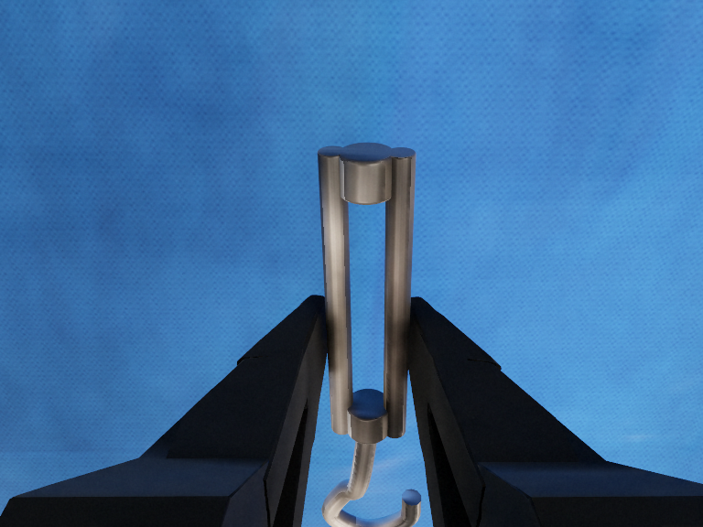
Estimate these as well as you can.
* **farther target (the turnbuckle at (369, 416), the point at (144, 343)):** the point at (144, 343)
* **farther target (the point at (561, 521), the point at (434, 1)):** the point at (434, 1)
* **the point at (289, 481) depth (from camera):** 4.3 inches
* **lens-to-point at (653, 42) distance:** 6.2 inches
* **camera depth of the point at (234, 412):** 3.7 inches
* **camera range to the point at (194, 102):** 6.5 inches
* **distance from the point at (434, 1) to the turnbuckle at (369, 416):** 4.0 inches
